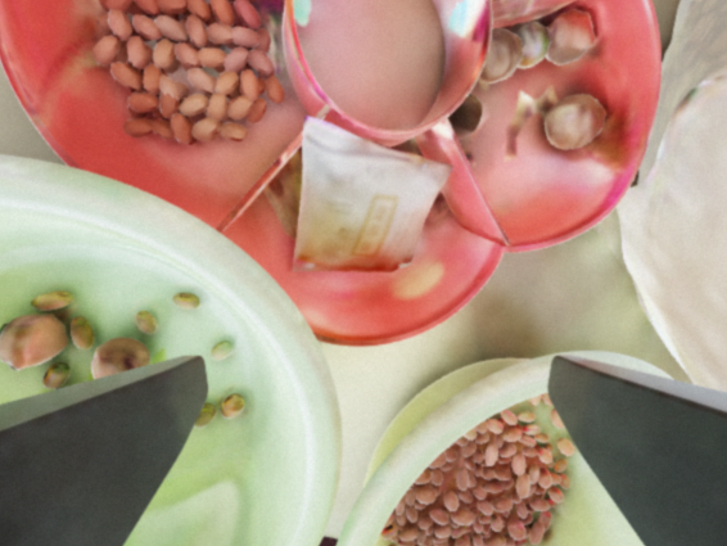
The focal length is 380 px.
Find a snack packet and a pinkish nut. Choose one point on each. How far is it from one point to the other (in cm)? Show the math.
Snack packet: pixel (361, 208), depth ≈ 18.3 cm
Pinkish nut: pixel (36, 334), depth ≈ 17.3 cm
Gap across the image ≈ 16.0 cm
Depth gap = 18.3 - 17.3 = 1.0 cm
Straight-line distance = √(gap across the image² + depth gap²) = √(16.0² + 1.0²) = 16.0 cm
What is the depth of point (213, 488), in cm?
22.3
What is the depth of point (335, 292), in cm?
21.6
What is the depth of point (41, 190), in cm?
11.8
